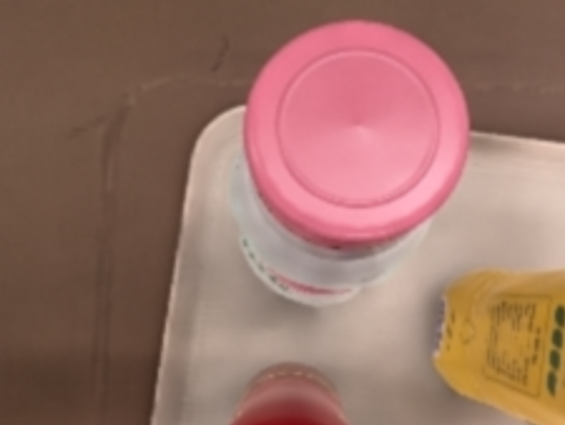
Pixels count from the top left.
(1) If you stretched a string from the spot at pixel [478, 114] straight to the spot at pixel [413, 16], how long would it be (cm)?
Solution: 6.6 cm
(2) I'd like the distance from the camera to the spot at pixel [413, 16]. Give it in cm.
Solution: 30.9 cm
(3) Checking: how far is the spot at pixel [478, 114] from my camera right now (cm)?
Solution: 30.0 cm
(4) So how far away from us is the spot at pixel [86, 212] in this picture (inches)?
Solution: 11.6 in
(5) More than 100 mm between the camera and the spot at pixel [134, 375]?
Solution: Yes
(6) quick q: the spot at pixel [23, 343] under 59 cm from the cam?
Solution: Yes
